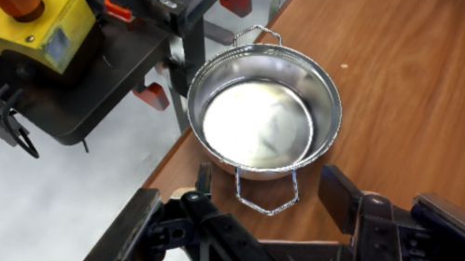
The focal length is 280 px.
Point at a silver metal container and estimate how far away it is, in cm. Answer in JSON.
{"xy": [242, 86], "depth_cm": 22.6}
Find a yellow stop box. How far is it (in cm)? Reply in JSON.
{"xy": [55, 33], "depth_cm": 25.0}
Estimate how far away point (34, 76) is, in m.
0.280
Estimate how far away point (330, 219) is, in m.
0.183
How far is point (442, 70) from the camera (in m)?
0.229
